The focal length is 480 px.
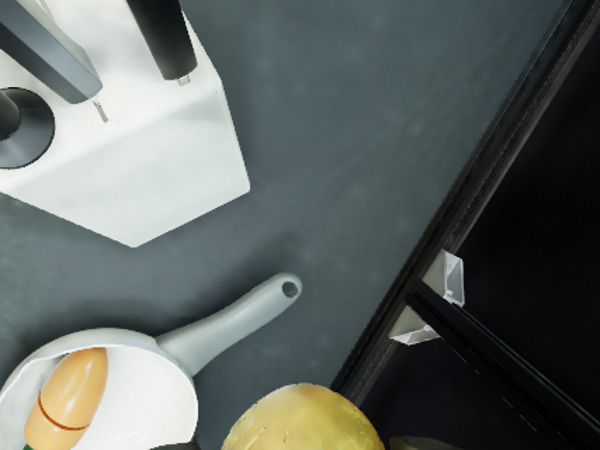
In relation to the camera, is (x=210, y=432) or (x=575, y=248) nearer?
(x=575, y=248)

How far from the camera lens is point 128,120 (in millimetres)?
142

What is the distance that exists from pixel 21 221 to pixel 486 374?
0.272 metres

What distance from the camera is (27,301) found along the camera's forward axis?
0.941 feet

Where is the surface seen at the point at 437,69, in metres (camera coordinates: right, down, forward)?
(0.090, -0.101, 0.316)

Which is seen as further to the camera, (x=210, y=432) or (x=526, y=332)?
(x=210, y=432)

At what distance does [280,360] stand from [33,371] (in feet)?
0.527

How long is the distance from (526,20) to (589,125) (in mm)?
83

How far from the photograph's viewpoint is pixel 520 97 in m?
0.328

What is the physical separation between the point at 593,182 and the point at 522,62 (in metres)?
0.102

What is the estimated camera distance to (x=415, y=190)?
0.343 m

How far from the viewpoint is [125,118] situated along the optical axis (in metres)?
0.142

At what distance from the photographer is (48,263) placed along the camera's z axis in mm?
283

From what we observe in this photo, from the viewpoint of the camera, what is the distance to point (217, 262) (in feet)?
1.034

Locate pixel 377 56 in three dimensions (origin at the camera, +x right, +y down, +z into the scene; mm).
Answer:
(48, -104, 300)

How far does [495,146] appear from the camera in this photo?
0.330 metres

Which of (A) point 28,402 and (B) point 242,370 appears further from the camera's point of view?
(B) point 242,370
